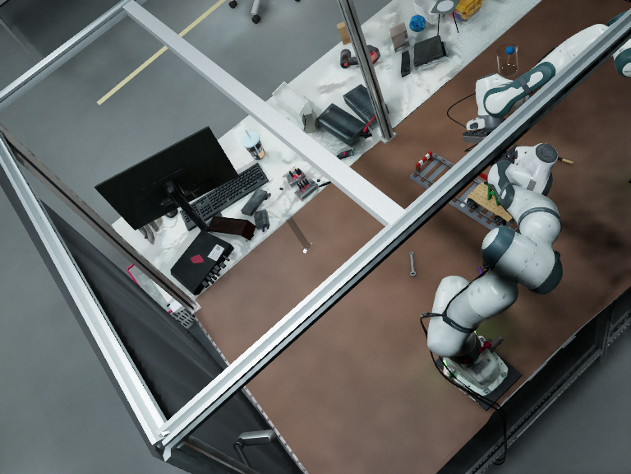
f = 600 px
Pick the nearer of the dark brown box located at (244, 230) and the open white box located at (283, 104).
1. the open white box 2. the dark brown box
2
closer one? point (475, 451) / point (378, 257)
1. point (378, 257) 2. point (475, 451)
1
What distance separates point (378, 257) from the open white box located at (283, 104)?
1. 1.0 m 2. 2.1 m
2
